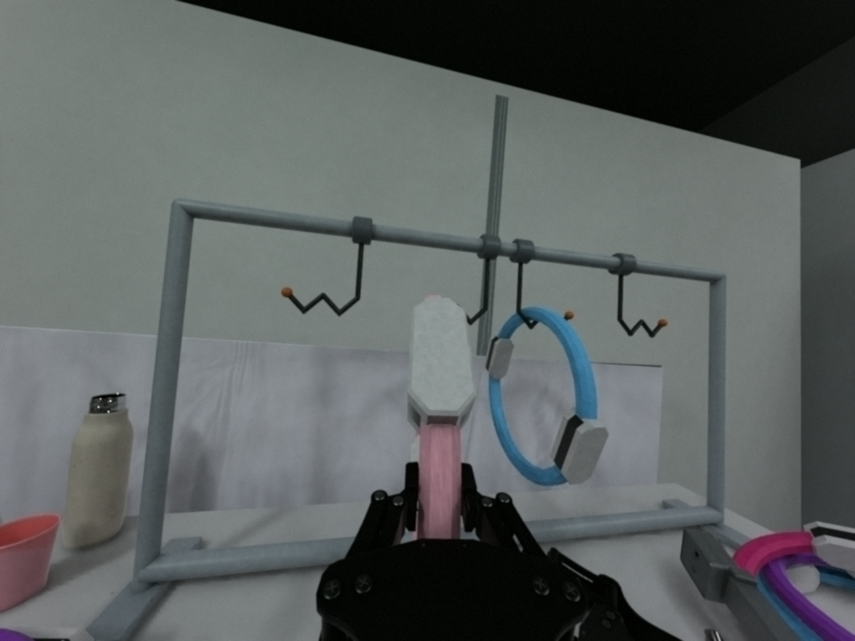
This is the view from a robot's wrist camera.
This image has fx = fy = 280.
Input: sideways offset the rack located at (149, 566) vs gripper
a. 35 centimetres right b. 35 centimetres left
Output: b. 35 centimetres left
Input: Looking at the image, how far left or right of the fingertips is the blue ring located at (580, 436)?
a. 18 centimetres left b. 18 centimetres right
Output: b. 18 centimetres right
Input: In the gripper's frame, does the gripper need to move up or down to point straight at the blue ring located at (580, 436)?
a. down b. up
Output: a. down
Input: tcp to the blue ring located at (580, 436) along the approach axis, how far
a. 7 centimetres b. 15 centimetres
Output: b. 15 centimetres
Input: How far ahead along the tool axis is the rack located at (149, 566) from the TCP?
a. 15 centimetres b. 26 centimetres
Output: a. 15 centimetres
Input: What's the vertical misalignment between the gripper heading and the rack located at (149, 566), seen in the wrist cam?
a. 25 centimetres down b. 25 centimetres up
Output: a. 25 centimetres down
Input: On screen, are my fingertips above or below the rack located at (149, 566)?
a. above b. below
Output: a. above
